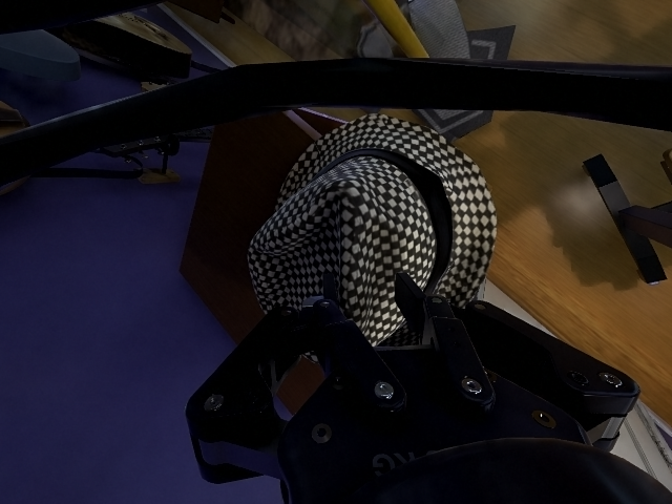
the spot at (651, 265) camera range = 110 cm
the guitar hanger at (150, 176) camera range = 69 cm
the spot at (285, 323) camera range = 11 cm
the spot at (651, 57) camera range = 104 cm
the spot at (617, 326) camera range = 131 cm
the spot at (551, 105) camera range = 2 cm
